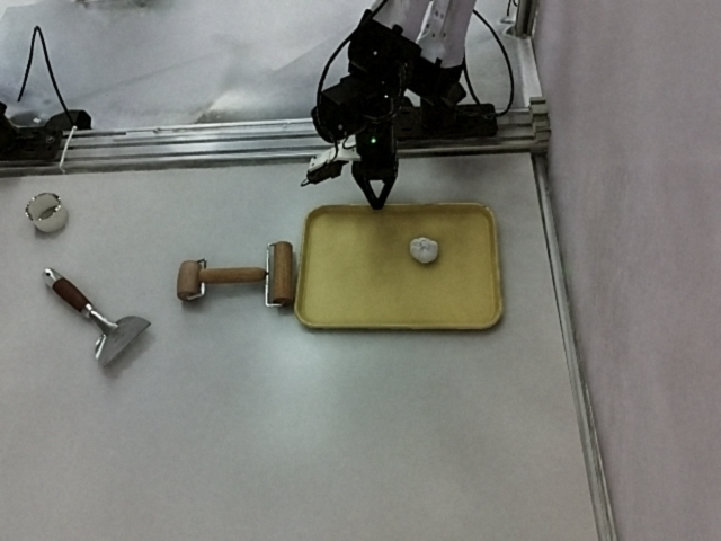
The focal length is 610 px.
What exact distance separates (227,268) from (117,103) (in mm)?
496

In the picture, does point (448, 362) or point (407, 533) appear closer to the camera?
point (407, 533)

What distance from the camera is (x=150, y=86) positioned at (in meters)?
1.216

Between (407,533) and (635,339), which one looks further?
(407,533)

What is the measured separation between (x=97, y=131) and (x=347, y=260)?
1.872 feet

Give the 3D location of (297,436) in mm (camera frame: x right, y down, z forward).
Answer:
(-84, 224, 825)

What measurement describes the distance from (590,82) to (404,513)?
0.598m

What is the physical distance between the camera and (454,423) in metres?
0.817

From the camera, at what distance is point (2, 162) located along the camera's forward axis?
3.742 ft

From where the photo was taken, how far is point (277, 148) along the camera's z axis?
1093 mm

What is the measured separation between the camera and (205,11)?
1332mm

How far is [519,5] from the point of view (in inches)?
45.34

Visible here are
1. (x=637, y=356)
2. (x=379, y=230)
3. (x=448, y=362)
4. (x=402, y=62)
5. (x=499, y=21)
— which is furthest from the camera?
(x=499, y=21)

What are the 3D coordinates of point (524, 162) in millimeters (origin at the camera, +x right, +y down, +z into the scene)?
(279, -183, 1043)

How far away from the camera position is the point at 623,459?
700 millimetres

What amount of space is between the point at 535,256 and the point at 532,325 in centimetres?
11.9

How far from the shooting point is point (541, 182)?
104.0 cm
